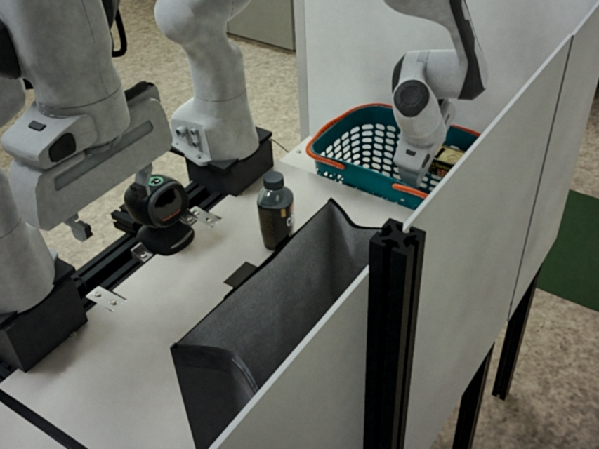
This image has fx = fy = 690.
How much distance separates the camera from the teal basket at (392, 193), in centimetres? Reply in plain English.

The depth is 145 centimeters.

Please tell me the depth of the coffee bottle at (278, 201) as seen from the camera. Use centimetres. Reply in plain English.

The camera is 128 centimeters from the coffee bottle at (278, 201).

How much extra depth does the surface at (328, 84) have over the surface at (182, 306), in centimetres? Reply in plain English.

54 centimeters behind.

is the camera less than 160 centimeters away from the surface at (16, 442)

yes

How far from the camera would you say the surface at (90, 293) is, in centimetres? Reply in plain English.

129 centimeters.

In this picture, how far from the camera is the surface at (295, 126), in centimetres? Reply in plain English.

Its depth is about 321 centimeters.

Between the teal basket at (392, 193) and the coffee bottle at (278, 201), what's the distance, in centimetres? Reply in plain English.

Somewhere around 29 centimeters.

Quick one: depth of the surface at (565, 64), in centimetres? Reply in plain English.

It's about 108 centimeters away.

